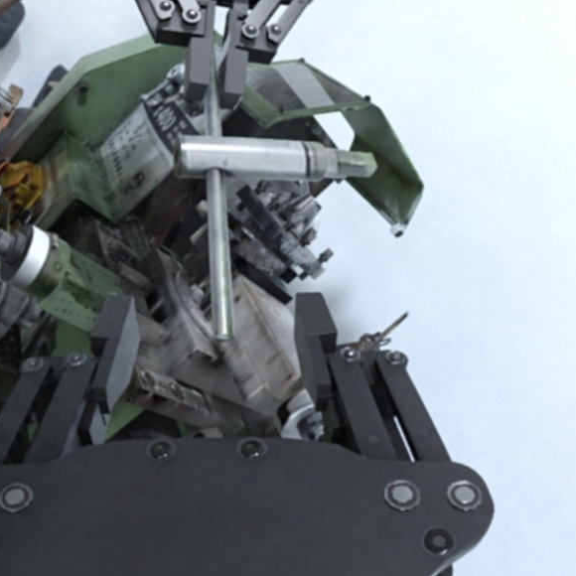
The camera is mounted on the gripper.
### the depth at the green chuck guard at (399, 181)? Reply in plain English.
The camera is 0.491 m from the green chuck guard at (399, 181).

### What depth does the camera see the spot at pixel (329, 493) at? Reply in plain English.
Maybe 0.070 m.

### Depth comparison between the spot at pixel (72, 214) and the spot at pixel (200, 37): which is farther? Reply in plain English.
The spot at pixel (72, 214), by depth.

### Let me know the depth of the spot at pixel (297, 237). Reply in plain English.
It's about 0.367 m away.

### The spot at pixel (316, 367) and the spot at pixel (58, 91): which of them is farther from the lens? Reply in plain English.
It's the spot at pixel (58, 91).

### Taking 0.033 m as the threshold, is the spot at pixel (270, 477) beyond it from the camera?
Yes.

